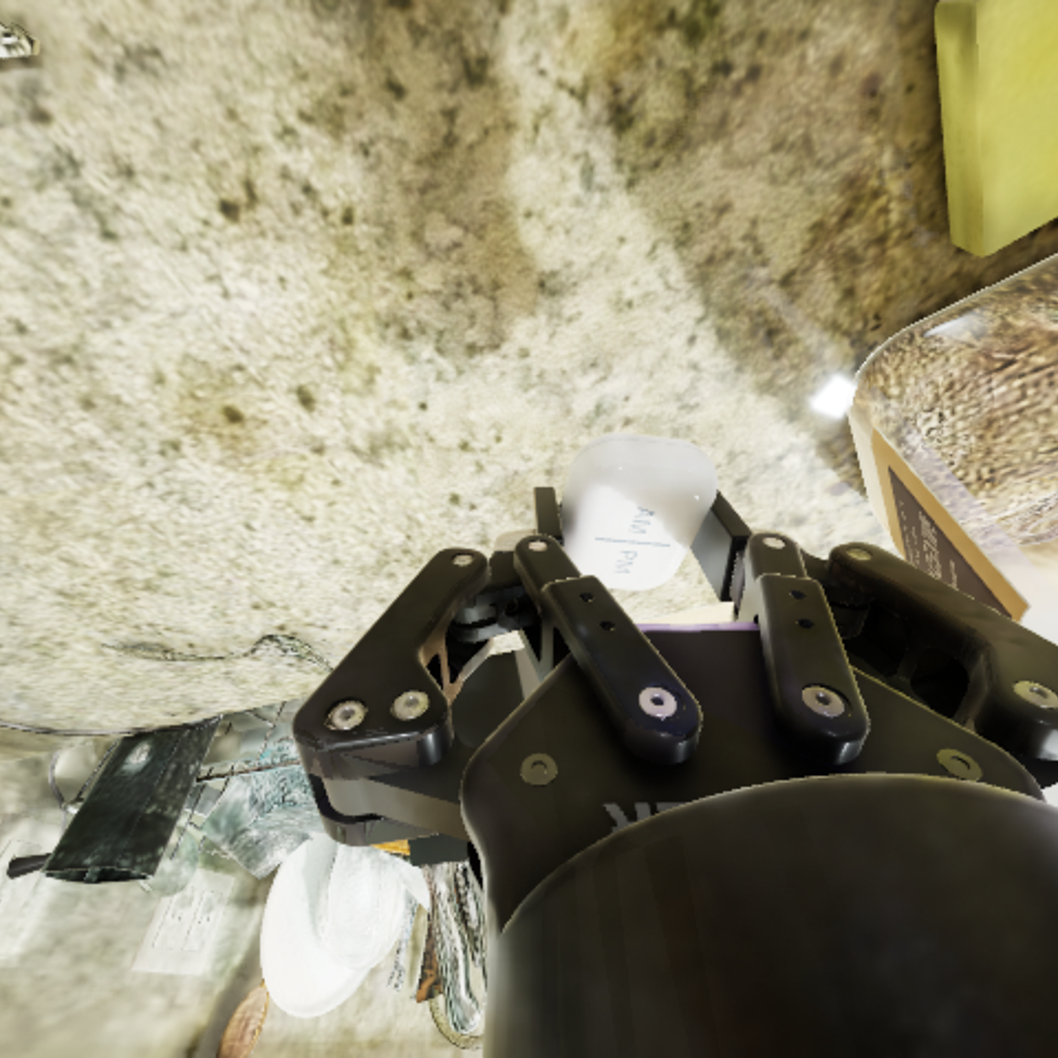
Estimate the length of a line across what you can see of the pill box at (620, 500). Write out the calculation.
Physical span ≈ 4.5 cm
Edges: (566, 473), (694, 537)
Apparent span = √((694 - 566)² + (537 - 473)²) = 143 px
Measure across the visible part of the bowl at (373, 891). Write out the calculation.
Physical span ≈ 8.3 cm
Edges: (328, 904), (391, 909)
Apparent span = √((391 - 328)² + (909 - 904)²) = 63 px
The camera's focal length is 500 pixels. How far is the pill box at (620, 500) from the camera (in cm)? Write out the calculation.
Distance = focal length · physical span / apparent span = 500 · 4.5 / 143 = 15.7 cm
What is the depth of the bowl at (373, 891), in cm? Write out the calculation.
Distance = focal length · physical span / apparent span = 500 · 8.3 / 63 = 65.9 cm
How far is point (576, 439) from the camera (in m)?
0.237
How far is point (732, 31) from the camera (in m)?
0.140
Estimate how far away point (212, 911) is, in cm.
72.2
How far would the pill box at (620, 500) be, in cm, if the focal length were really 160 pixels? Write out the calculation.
Distance = focal length · physical span / apparent span = 160 · 4.5 / 143 = 5.0 cm
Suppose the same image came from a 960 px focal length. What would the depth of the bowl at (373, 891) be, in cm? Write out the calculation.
Distance = focal length · physical span / apparent span = 960 · 8.3 / 63 = 126.5 cm
